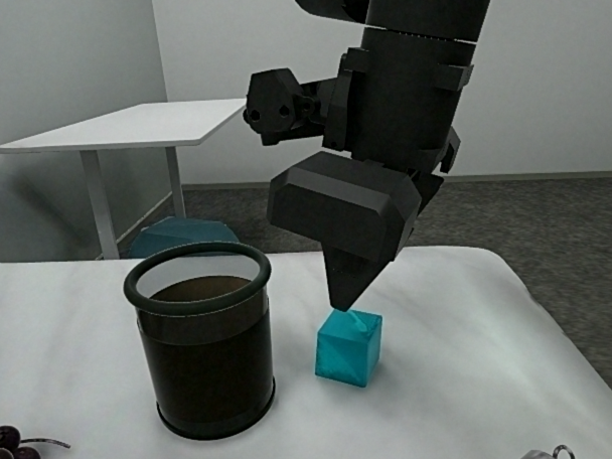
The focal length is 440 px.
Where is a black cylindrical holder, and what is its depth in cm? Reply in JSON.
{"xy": [207, 358], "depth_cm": 24.8}
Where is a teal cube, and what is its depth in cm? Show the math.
Location: (354, 361)
Endpoints: (341, 381), (355, 310)
Apparent size = √((355 - 341)² + (381 - 310)²) = 72 px
Actual size ≈ 5.3 cm
Depth = focal length × actual size / apparent size = 440 × 5.3 / 72 = 32.4 cm
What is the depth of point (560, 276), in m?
1.883
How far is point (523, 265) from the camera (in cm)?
199.5
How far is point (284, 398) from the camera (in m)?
0.305
